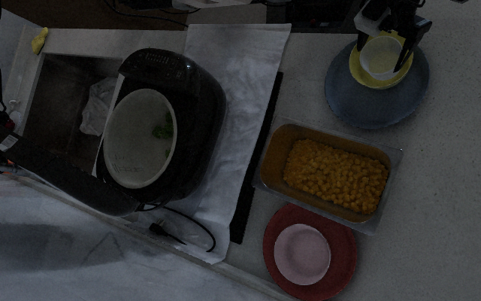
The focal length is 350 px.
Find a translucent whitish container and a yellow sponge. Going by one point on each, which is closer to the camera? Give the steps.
Translucent whitish container: at (385, 53), depth ≈ 71.8 cm
Yellow sponge: at (39, 41), depth ≈ 140.7 cm
Compare the depths: 71.8 < 140.7
Closer to the camera: translucent whitish container
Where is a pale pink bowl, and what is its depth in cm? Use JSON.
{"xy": [295, 250], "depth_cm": 75.6}
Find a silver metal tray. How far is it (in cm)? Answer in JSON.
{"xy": [275, 153], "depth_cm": 75.2}
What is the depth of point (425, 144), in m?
0.671
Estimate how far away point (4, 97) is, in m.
1.418
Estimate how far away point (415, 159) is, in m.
0.675
